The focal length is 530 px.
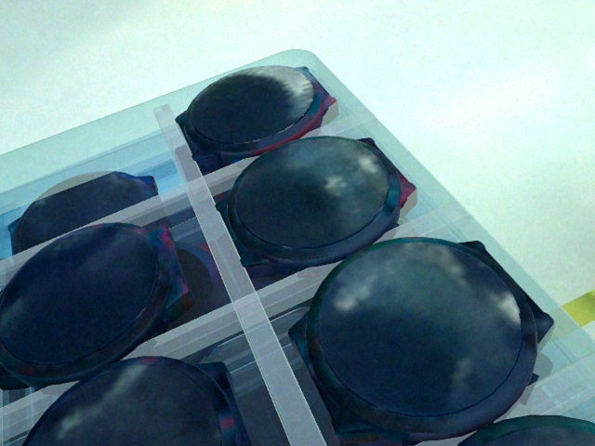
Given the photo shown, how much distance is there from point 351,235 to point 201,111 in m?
0.087

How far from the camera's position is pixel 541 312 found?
12.5 cm

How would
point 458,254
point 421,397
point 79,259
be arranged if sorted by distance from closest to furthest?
point 421,397, point 458,254, point 79,259

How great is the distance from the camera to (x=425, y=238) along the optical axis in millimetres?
143

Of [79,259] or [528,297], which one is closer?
[528,297]

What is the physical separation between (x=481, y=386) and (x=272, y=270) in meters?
0.065

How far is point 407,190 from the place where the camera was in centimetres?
15.9

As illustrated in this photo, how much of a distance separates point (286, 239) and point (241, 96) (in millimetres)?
76

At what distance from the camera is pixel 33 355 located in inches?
5.46

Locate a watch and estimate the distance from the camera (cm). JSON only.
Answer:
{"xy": [231, 134], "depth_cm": 18.7}

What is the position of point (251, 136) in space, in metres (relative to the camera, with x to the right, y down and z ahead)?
(-0.016, -0.030, 0.184)

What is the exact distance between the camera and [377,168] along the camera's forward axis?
0.533 ft

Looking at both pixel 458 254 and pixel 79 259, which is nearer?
pixel 458 254

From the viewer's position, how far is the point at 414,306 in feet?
0.421

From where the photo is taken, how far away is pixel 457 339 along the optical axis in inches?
4.75

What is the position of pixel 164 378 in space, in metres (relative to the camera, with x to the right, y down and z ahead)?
(-0.032, 0.037, 0.127)

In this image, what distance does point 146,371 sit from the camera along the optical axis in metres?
0.130
